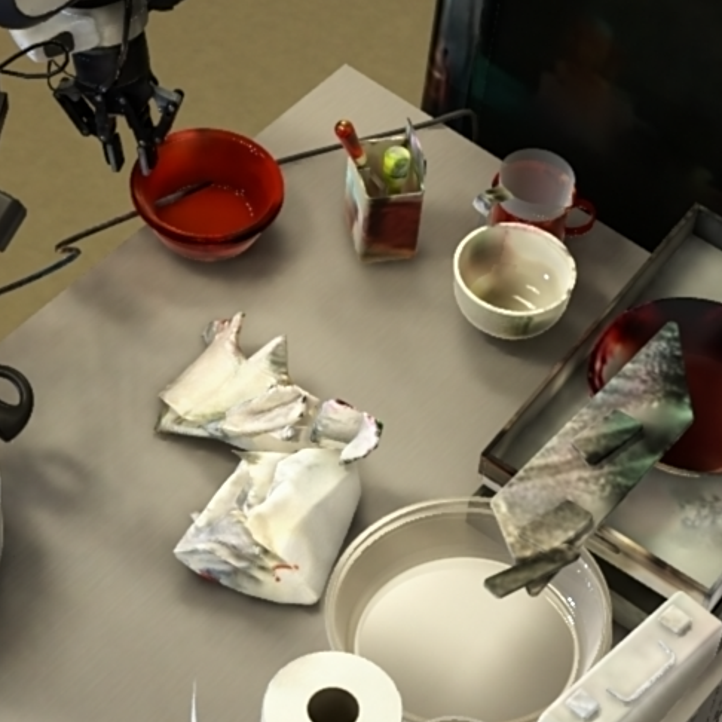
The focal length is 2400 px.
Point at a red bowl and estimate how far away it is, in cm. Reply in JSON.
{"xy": [226, 202], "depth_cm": 252.6}
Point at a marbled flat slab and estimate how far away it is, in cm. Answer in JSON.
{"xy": [655, 418], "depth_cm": 231.8}
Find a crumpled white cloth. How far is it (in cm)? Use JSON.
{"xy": [208, 389], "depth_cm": 235.2}
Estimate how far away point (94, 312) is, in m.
2.429
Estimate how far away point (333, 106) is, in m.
2.650
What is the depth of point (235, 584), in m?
2.253
